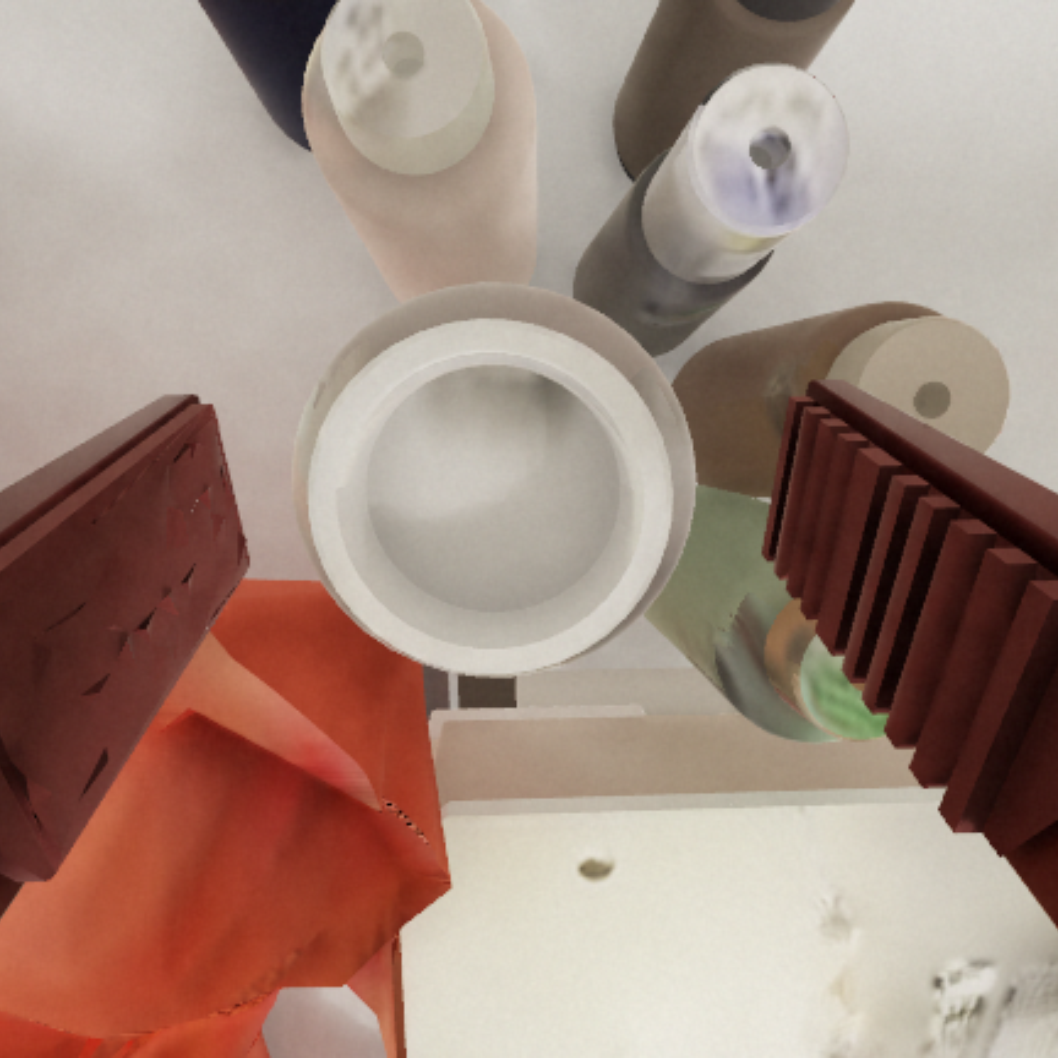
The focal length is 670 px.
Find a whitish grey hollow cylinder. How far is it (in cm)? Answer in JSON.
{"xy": [491, 476], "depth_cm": 9.5}
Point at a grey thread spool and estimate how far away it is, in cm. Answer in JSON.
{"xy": [757, 194], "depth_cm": 11.8}
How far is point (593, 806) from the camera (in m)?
0.16
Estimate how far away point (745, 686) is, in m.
0.15
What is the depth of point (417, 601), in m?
0.09
